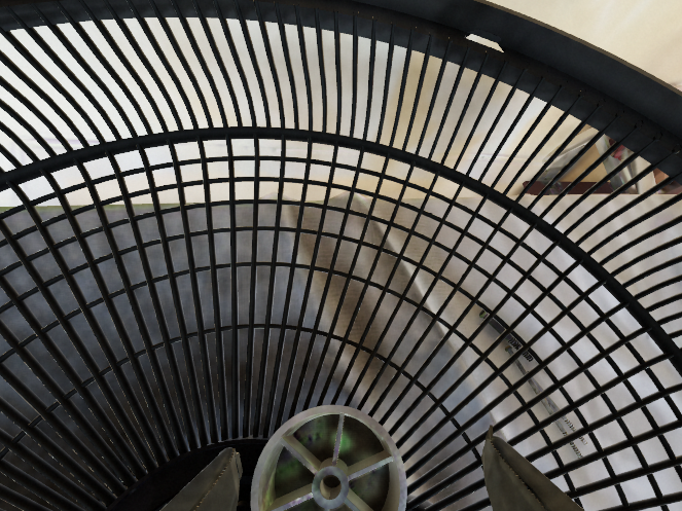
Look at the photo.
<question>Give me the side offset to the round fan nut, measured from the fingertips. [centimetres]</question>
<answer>1.1 cm to the left</answer>
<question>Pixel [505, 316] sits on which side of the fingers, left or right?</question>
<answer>Right</answer>
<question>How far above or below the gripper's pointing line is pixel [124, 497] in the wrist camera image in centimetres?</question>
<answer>2.9 cm down</answer>
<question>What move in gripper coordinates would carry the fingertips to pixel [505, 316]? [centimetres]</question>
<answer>10.0 cm to the right, 1.4 cm down and 11.5 cm forward</answer>
